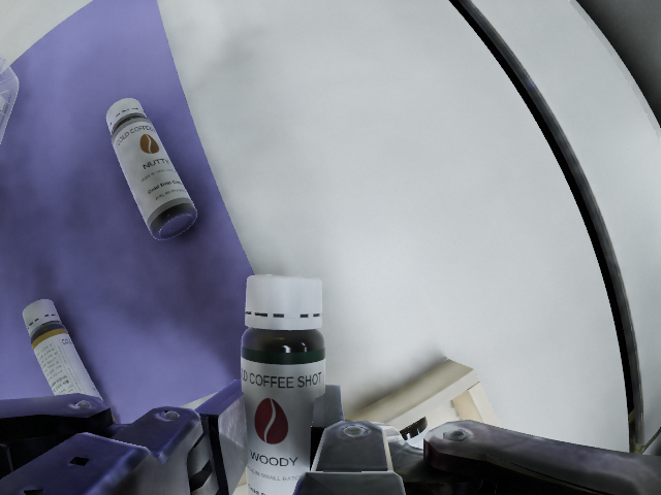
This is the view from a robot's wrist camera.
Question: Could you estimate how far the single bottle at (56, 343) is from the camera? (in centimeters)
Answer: I'd say 11.7 centimeters.

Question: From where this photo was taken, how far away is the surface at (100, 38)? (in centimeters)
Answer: Its depth is about 16.2 centimeters.

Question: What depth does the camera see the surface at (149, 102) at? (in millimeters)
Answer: About 154 millimeters.

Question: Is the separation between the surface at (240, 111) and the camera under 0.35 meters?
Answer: yes

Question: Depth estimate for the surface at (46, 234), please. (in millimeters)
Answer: Somewhere near 142 millimeters.

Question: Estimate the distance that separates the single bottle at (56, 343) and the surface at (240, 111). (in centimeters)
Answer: 15.5 centimeters

